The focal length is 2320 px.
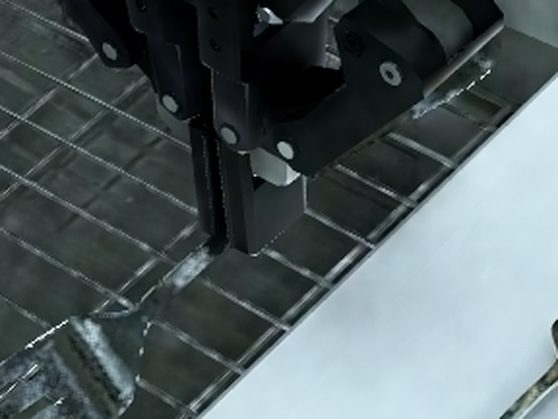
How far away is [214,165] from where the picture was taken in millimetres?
534

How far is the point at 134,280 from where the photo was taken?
896mm

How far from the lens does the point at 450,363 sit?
57.7cm

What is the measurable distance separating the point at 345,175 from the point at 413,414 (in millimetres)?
402

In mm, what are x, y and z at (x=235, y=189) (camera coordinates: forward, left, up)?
(533, 10, 5)

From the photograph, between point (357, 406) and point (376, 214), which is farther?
point (376, 214)

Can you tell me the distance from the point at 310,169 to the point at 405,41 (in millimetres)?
52

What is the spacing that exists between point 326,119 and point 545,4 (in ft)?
1.53

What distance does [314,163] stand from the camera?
49.9 centimetres

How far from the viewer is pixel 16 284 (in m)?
0.93

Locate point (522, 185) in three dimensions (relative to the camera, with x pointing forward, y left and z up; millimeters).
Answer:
(620, -65, 6)

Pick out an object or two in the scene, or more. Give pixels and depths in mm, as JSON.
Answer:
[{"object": "fork", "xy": [88, 371], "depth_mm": 512}]

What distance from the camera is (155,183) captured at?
969 mm

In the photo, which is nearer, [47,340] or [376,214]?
[47,340]

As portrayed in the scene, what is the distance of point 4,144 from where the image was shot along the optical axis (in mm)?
990

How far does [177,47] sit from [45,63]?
523 mm

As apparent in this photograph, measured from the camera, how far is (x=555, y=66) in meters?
0.95
